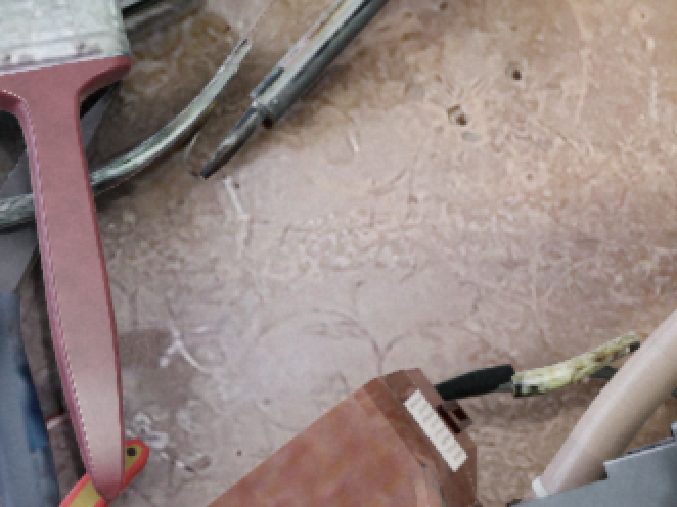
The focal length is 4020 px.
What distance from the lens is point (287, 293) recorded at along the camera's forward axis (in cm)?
131.5

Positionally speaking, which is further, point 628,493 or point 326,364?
point 326,364

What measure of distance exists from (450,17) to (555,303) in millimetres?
108

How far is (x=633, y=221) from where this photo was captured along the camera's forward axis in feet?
4.338

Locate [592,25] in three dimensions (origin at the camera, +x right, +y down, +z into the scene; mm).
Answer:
(85, -76, 1349)

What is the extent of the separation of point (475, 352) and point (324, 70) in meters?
0.109

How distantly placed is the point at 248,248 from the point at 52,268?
0.073 metres

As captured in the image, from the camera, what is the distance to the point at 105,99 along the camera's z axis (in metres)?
1.332

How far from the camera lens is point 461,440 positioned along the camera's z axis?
3.993 feet

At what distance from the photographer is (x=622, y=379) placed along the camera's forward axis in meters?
1.175

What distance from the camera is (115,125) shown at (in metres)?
1.339

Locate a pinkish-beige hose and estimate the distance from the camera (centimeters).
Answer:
[596,446], 117.6 centimeters

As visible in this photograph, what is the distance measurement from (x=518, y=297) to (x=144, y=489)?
5.42 inches

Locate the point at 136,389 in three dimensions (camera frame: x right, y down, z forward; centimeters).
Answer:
(-6.6, 4.4, 130.3)

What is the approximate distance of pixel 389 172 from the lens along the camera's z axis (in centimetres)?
133.0

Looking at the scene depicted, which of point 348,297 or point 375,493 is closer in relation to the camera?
point 375,493

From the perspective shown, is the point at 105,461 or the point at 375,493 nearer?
the point at 375,493

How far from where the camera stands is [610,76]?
134.2 cm
